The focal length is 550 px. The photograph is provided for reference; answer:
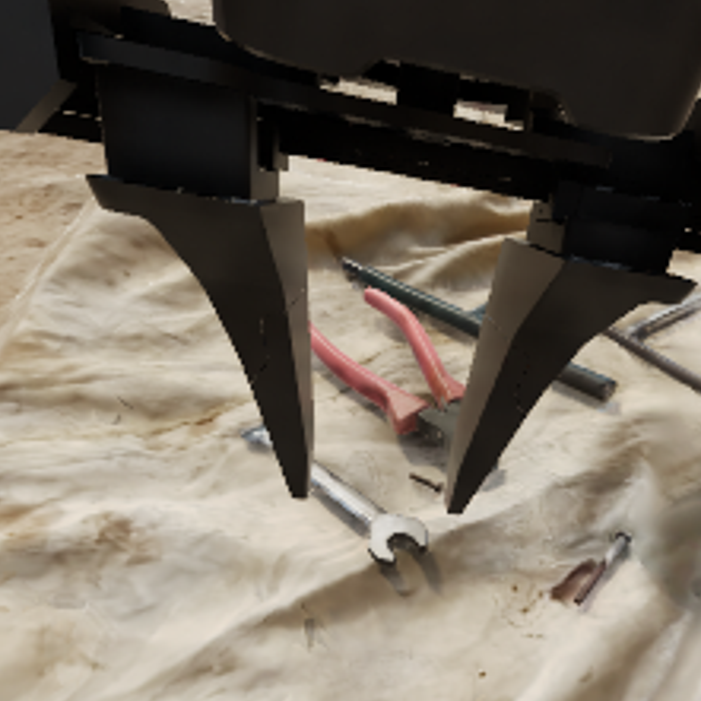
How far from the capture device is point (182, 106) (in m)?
0.113

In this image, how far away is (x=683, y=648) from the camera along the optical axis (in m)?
0.183

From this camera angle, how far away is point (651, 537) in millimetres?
231

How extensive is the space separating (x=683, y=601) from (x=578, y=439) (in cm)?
9.9

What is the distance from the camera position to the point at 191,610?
212mm

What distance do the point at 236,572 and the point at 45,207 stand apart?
43.6 centimetres

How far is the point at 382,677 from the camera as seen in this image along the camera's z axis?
187mm

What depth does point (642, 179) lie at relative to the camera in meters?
0.124

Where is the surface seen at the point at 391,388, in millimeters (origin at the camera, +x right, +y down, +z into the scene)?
(24, 28, 301)

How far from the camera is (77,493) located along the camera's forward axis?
264 millimetres

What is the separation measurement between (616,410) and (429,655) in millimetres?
187

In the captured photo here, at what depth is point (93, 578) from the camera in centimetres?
22.4

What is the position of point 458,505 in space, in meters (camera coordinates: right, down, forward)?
(0.030, 0.045, 0.141)
